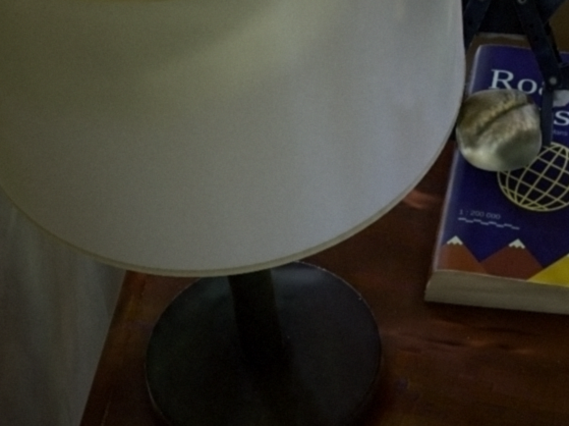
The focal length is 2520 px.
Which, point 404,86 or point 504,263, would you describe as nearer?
point 404,86

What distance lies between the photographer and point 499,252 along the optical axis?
157.7cm

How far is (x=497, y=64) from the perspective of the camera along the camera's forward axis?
1.67m

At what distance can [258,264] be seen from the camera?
4.197 feet

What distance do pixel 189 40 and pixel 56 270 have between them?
2.407ft

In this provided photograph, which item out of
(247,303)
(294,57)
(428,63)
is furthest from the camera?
(247,303)

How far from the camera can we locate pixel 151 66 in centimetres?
115.2

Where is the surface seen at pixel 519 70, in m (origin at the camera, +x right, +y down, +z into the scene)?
(0.156, -0.095, 1.669)

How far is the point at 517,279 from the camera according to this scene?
1.56 m

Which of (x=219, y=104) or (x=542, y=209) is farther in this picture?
(x=542, y=209)

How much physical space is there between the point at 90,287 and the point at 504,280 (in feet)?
1.62

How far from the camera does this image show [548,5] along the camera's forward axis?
5.137ft

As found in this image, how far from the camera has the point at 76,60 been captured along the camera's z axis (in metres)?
1.16

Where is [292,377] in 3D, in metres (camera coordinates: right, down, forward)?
(0.005, 0.100, 1.540)

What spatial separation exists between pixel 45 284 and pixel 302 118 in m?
0.65

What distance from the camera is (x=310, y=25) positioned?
3.787ft

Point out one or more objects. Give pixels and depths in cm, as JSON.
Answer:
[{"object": "table lamp", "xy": [352, 33], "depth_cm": 117.7}, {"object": "stone", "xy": [485, 121], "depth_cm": 159.0}]

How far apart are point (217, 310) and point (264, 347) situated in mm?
60
